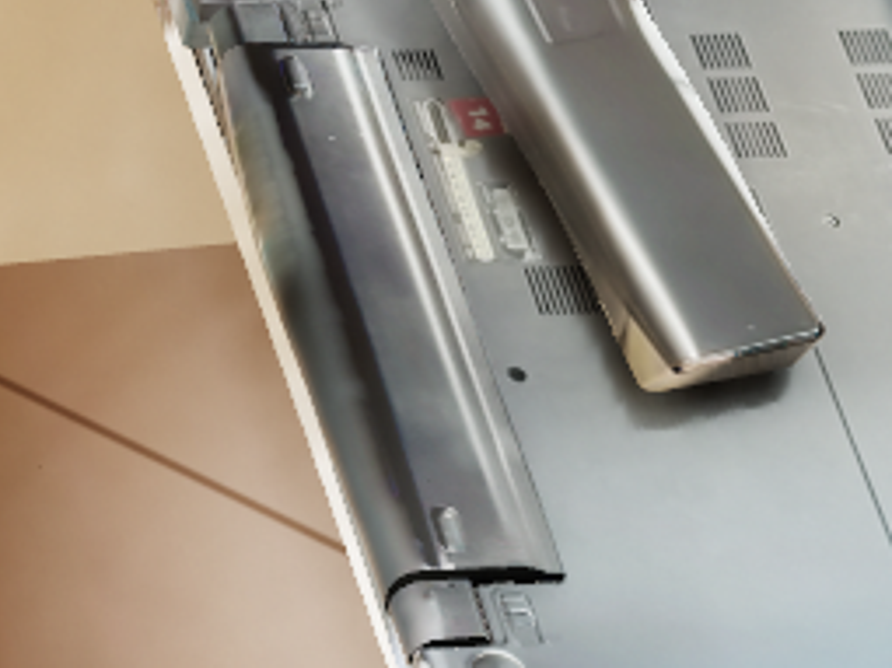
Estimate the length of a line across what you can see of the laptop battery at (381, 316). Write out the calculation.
Actual size ~ 5.7 cm
Edge pixels: (290, 350), (461, 288)
Size in pixels = sqrt((461 - 290)**2 + (350 - 288)**2) = 182 px
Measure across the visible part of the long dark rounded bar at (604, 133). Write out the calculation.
Actual size ~ 5.5 cm
Edge pixels: (535, 172), (691, 86)
Size in pixels = sqrt((691 - 535)**2 + (172 - 86)**2) = 178 px
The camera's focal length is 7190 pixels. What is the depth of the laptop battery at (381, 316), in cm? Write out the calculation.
Distance from the camera = focal length * actual size / size in pixels = 7190 * 5.7 / 182 = 225.2 cm
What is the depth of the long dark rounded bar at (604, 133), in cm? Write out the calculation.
Distance from the camera = focal length * actual size / size in pixels = 7190 * 5.5 / 178 = 222.2 cm
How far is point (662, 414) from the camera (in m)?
2.12
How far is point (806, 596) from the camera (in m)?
2.07
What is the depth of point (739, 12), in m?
2.26
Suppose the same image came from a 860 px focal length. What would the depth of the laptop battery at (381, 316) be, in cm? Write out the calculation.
Distance from the camera = focal length * actual size / size in pixels = 860 * 5.7 / 182 = 26.9 cm
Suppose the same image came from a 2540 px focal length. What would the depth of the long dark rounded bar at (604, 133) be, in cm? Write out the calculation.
Distance from the camera = focal length * actual size / size in pixels = 2540 * 5.5 / 178 = 78.5 cm
